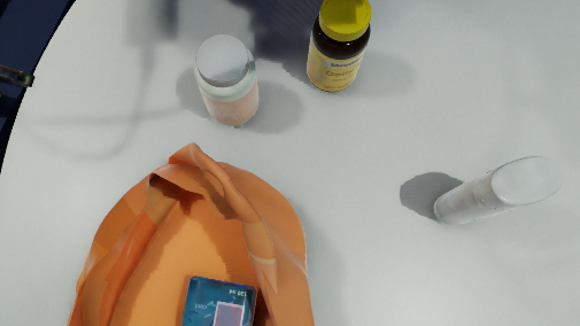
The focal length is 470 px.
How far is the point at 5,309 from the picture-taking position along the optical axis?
404 mm

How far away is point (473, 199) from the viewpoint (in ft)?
1.15

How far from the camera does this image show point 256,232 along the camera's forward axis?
302mm

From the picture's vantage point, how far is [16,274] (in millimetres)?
411

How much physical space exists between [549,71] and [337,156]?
220 mm

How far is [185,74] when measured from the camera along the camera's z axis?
462mm

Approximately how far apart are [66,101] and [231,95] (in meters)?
0.19

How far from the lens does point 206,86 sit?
0.37m

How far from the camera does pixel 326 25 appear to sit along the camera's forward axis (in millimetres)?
358

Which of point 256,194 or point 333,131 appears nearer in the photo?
point 256,194

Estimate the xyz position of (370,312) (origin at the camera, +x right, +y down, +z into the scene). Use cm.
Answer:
(6.6, 12.4, 41.4)

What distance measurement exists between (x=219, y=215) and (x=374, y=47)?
249 mm

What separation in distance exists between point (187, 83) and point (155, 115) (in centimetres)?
4.5

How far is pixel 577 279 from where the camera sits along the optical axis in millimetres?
426

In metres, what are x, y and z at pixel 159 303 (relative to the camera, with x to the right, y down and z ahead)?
(-0.113, 0.121, 0.408)

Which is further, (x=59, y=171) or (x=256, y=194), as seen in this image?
(x=59, y=171)

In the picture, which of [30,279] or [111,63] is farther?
[111,63]

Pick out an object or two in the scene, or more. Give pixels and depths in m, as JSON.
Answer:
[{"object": "bottle", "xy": [239, 95], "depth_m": 0.381}, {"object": "white container", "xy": [472, 203], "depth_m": 0.355}]
